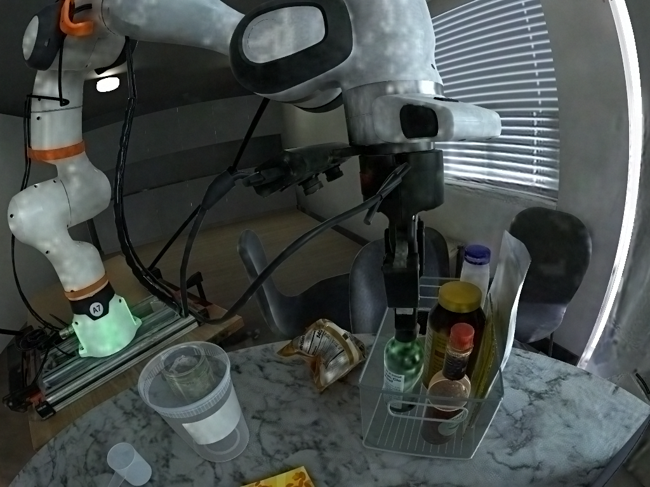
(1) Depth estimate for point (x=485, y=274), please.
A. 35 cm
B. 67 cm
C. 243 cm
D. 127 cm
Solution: A.
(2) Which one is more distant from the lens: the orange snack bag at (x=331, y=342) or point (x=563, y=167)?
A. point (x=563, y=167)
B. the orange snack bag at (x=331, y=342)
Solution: A.
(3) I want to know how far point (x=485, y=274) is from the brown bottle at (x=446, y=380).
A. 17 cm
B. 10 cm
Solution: A.
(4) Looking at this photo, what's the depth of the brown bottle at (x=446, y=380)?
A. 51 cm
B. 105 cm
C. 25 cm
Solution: C.
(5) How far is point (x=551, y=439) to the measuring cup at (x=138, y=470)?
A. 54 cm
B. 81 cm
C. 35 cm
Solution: A.
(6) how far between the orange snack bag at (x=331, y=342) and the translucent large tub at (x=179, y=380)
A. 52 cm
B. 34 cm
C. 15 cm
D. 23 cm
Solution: D.
